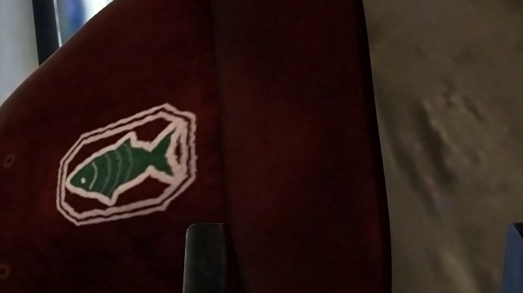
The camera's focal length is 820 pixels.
Am I, at my fingertips, closer than 0.02 m to the surface at (330, 217)?
A) Yes B) No
B)
Is the surface at (32, 195) sitting left or right of the fingertips?
A) left B) right
A)
Camera-to-surface at (131, 150) range?
A) 0.269 m B) 0.173 m C) 0.418 m
A)
can u tell if the surface at (131, 150) is left or right of gripper
A) left B) right
A)
how far ahead along the gripper direction is the surface at (32, 195)
A) 0.120 m B) 0.178 m
A)
